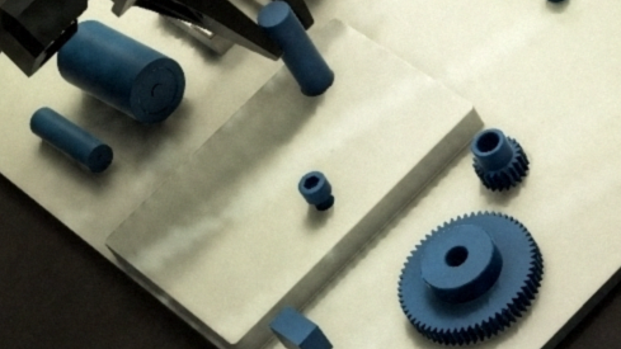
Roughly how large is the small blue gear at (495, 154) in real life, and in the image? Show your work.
Real span ~ 2.8 cm
Endpoints: (481, 131), (515, 187)
Span in pixels = sqrt((515 - 481)**2 + (187 - 131)**2) = 66 px
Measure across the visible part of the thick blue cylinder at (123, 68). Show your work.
Real span ~ 3.3 cm
Endpoints: (105, 102), (138, 41)
Span in pixels = sqrt((138 - 105)**2 + (102 - 41)**2) = 69 px
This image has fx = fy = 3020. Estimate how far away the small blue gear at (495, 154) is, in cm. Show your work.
Depth = focal length * real span / span in pixels = 3020 * 2.8 / 66 = 128.1 cm
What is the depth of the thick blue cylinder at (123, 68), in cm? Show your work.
Depth = focal length * real span / span in pixels = 3020 * 3.3 / 69 = 144.4 cm
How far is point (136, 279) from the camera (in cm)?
136.0
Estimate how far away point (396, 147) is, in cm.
132.4
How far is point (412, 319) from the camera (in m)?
1.263
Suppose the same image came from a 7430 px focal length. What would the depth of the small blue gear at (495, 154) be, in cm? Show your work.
Depth = focal length * real span / span in pixels = 7430 * 2.8 / 66 = 315.2 cm
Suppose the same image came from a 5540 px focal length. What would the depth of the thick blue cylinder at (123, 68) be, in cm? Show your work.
Depth = focal length * real span / span in pixels = 5540 * 3.3 / 69 = 265.0 cm
